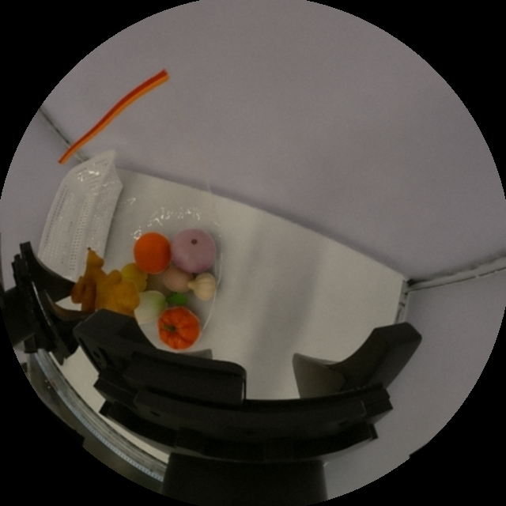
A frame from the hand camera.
Q1. Quick check: fingertips to the red-orange pumpkin at pixel <179, 322>, along the approach axis, how far? Round it.
A1. 4 inches

Q2. Relative to the gripper, is the pinkish egg at pixel <171, 277> on the left? Return a boolean.
A2. true

Q3. how far forward must the claw go to be level with the small beige garlic at pixel <205, 286>
Round it.
A3. 5 inches

